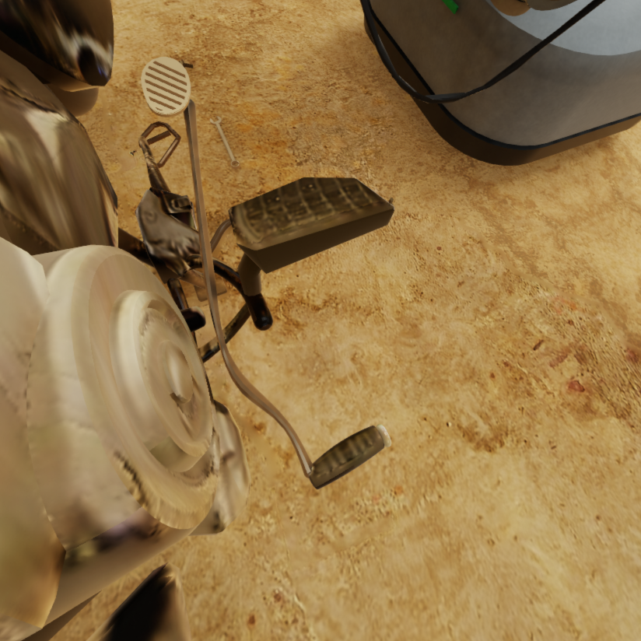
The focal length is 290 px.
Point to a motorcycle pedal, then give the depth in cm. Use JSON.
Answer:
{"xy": [165, 97], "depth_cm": 16.5}

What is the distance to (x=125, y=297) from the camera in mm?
123

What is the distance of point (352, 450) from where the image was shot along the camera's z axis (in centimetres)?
16.1

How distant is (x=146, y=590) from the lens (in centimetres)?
10.3

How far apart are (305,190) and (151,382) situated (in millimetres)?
132

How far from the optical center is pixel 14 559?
74 mm

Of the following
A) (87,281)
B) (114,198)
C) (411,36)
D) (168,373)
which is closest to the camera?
(87,281)

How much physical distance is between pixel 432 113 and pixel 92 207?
0.612 metres

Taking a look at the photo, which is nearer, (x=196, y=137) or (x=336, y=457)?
(x=336, y=457)

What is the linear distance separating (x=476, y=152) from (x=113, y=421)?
2.177 feet

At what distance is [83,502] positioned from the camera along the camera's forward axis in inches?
3.34

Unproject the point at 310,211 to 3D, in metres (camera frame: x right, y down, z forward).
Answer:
(-0.004, -0.069, 0.169)

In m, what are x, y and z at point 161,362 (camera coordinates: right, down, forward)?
(-0.066, 0.015, 0.131)

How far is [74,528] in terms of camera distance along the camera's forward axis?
0.086 metres

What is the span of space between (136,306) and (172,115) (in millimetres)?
128

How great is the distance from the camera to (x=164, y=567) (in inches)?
4.29

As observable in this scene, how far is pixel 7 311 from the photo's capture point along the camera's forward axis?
7.7 cm

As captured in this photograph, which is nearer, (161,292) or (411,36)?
(161,292)
